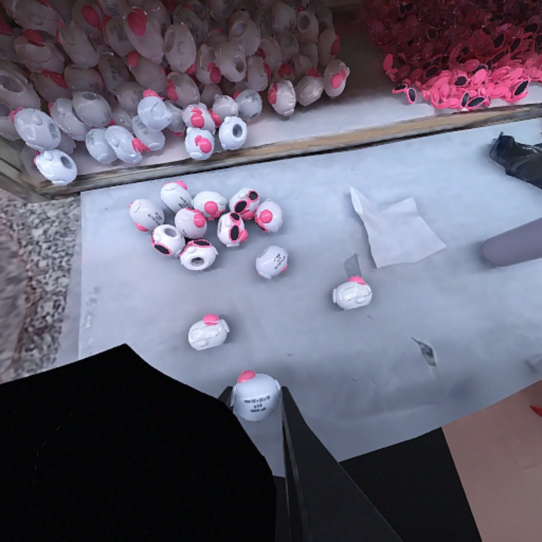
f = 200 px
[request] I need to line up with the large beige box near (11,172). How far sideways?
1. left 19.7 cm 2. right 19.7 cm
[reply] 1
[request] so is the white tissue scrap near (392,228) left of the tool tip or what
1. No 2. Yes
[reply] 1
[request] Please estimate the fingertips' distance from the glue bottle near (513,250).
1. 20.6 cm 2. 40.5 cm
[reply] 1
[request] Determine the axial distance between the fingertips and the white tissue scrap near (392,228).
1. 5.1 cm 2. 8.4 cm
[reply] 2
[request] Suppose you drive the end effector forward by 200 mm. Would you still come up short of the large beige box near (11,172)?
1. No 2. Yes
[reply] 1
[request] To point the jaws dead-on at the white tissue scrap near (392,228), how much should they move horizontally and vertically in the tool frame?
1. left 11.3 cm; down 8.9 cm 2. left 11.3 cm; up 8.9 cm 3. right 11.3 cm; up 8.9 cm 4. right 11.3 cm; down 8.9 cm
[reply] 3
